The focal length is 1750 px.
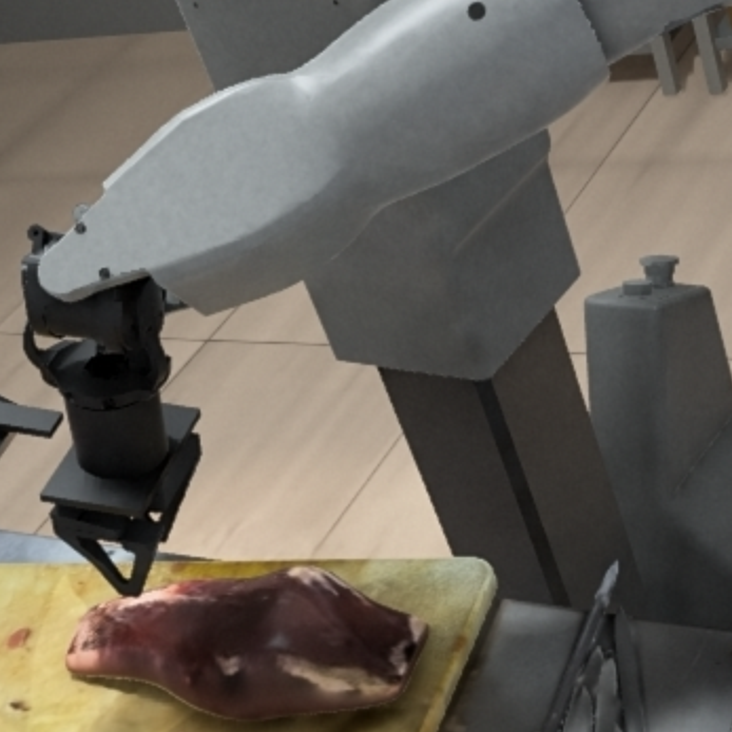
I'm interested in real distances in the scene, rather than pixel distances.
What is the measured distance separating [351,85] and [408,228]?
365mm

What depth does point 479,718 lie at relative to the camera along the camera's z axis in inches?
42.91

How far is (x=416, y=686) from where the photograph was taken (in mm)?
1111

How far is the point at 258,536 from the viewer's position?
2744mm

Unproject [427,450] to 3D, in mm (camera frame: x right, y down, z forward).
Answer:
(53, 73, 1520)

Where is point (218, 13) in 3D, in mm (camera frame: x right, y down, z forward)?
(-106, -253, 1309)

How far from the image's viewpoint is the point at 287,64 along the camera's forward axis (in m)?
1.297

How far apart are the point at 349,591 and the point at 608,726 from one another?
0.730 ft

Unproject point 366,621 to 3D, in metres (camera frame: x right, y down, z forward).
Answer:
(0.000, 0.168, 1.143)

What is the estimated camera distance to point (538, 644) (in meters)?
1.128

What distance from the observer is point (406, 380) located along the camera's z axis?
1.476 metres

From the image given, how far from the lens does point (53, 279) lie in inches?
38.91

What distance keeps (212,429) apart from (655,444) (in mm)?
1475

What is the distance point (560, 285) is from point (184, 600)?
0.439 metres

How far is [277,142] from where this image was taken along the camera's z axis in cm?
97.5

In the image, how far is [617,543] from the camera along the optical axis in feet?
5.255

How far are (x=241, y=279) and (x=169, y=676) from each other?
0.304 m
